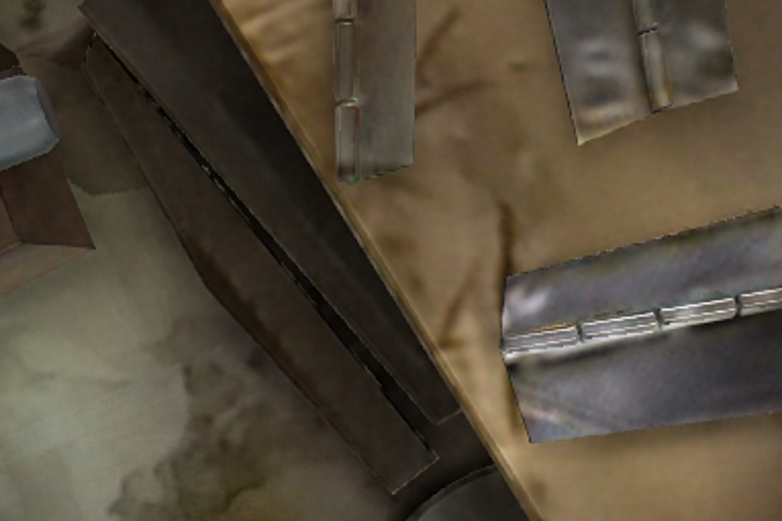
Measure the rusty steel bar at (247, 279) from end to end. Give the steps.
Real size ~ 13.4 cm
Edge pixels: (87, 80), (410, 482)
Apparent size = sqrt((410 - 87)**2 + (482 - 80)**2) = 516 px
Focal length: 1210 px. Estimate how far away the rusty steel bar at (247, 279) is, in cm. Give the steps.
Depth = focal length * real size / apparent size = 1210 * 13.4 / 516 = 31.4 cm
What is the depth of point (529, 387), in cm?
20.5
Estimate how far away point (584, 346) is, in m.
0.204
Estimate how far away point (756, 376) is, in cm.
20.3
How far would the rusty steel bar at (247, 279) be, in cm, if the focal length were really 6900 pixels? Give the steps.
Depth = focal length * real size / apparent size = 6900 * 13.4 / 516 = 179.2 cm
